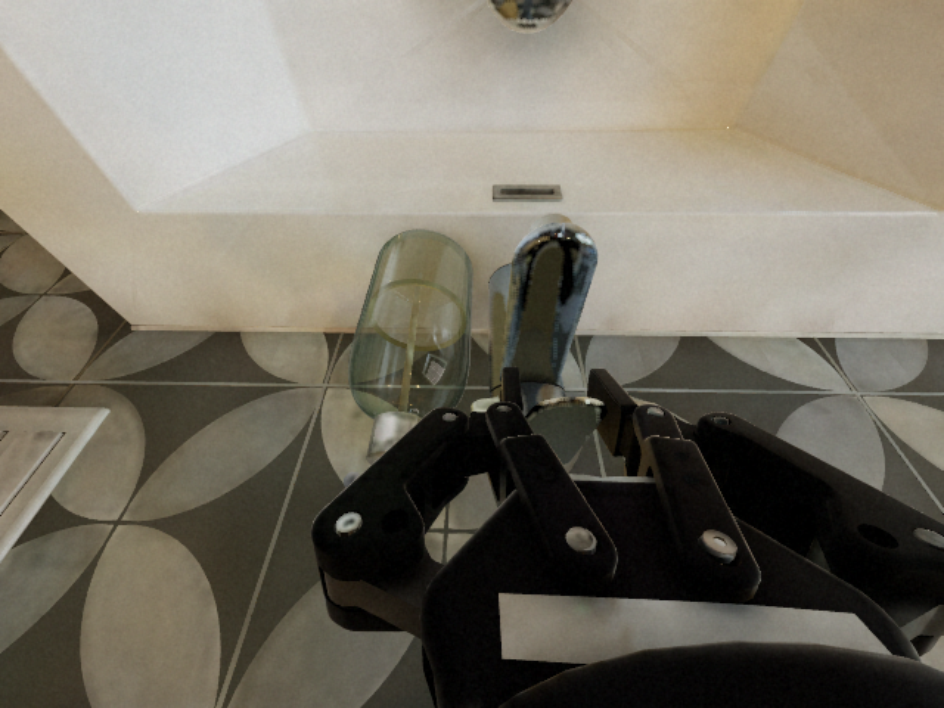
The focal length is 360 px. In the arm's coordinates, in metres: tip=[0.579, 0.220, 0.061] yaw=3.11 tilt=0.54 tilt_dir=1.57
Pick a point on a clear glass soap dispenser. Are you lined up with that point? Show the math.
Clear glass soap dispenser: pixel (432, 313)
Going straight down, the gripper lands at: (545, 339)
Error right in the image ≈ -0.061 m
Error up in the image ≈ -0.008 m (measured parallel to the ground, though from here the point appears above the landing spot)
Image right, in the arm's axes = (cos(yaw), sin(yaw)) = (cos(3.11), sin(3.11)) = (-1.000, 0.032)
Image up, in the arm's axes = (-sin(yaw), cos(yaw)) = (-0.032, -1.000)
Move = error right * image right + error up * image up = -0.061 * (-1.000, 0.032) + (-0.008) * (-0.032, -1.000) = (0.061, 0.006) m
New position = tip + move = (0.579, 0.220) + (0.061, 0.006) = (0.640, 0.226) m
Length of the move = sqrt(0.061^2 + 0.006^2) = 0.061 m
Lined up (within 0.02 m)? 0.061 >= 0.02, so no
